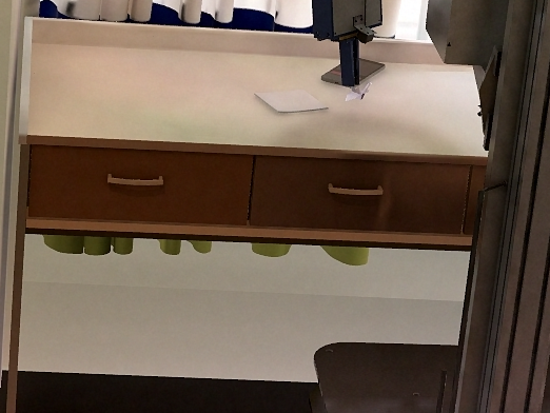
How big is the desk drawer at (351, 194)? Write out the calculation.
True size ≈ 38.6 cm
Opposite edges: (251, 190), (465, 199)
Apparent size = √((465 - 251)² + (199 - 190)²) = 214 px
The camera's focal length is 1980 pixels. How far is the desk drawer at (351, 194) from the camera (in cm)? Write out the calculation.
Depth = focal length · true size / apparent size = 1980 · 38.6 / 214 = 357.1 cm
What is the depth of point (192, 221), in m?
3.512
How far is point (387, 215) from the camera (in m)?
3.557
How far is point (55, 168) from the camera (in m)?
3.444
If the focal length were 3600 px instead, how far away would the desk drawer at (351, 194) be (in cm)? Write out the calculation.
Depth = focal length · true size / apparent size = 3600 · 38.6 / 214 = 649.3 cm
